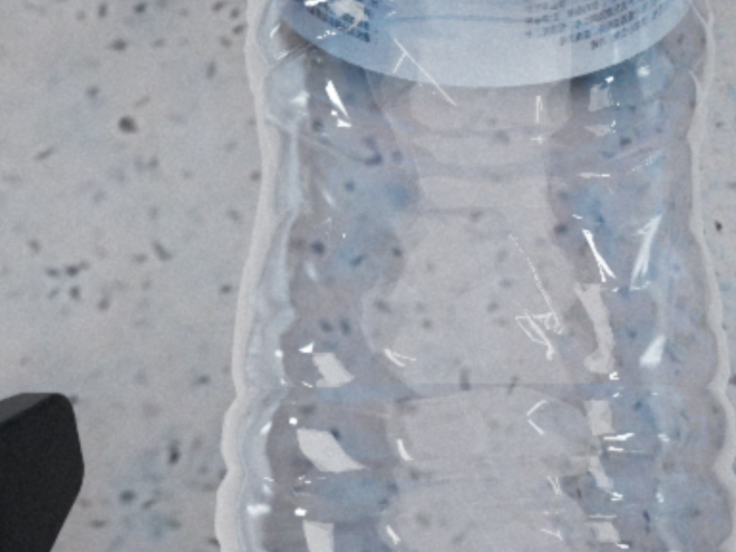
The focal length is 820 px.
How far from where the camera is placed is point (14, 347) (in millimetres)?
152

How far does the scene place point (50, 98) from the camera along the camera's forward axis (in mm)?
159

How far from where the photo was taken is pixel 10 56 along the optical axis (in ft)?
0.526

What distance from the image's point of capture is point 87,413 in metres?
0.150

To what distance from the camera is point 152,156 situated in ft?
0.514

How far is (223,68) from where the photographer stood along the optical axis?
159mm

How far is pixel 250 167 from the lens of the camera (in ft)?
0.512

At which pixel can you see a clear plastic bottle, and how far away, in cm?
[462, 451], 7.9 cm
